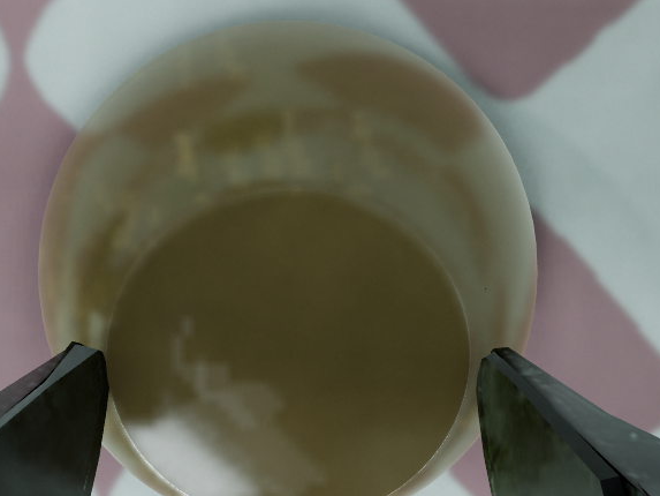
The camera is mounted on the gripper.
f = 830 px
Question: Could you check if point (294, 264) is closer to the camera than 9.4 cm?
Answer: No.

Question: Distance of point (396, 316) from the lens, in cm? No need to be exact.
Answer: From the viewpoint of this photo, point (396, 316) is 15 cm away.

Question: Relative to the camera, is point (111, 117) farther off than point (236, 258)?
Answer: Yes.

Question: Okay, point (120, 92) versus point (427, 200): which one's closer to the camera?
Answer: Between point (120, 92) and point (427, 200), the one more in the foreground is point (427, 200).

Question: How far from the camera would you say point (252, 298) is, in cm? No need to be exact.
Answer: Relative to the camera, point (252, 298) sits at a depth of 15 cm.

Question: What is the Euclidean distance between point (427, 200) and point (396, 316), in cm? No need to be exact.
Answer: The vector from point (427, 200) to point (396, 316) has a length of 2 cm.

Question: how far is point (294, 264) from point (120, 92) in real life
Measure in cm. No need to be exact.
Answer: The distance separating point (120, 92) and point (294, 264) is roughly 6 cm.

